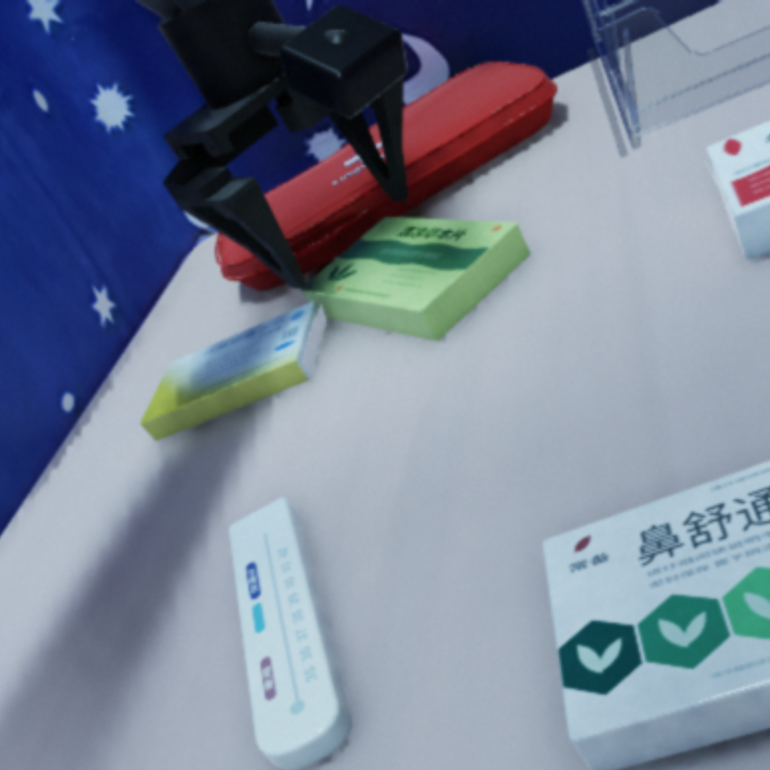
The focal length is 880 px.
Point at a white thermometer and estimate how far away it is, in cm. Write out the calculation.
Location: (291, 609)
Edge pixels: (244, 645), (326, 624)
Span in the image = √((326 - 244)² + (645 - 624)²) = 85 px
Actual span ≈ 3.1 cm
Depth = focal length × actual span / span in the image = 880 × 3.1 / 85 = 32.1 cm
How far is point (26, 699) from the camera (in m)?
0.380
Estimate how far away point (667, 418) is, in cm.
32.4
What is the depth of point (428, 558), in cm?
32.8
